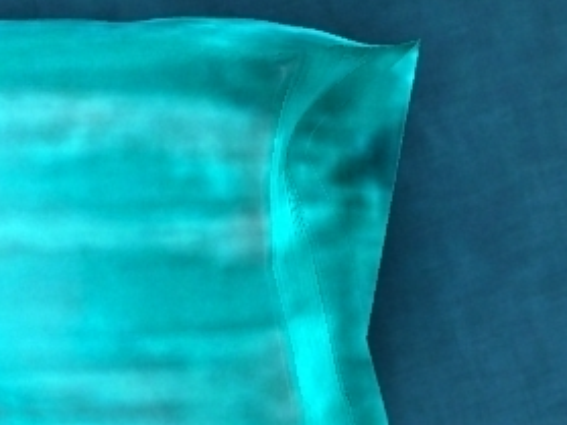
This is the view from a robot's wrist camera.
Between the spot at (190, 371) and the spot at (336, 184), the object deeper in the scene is the spot at (336, 184).
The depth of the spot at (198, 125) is 0.160m.
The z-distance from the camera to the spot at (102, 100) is 0.155m.
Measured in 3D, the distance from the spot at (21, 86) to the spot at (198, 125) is 0.033m.
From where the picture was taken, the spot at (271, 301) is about 0.171m away.
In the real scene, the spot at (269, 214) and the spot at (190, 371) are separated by 0.034m, point to point.
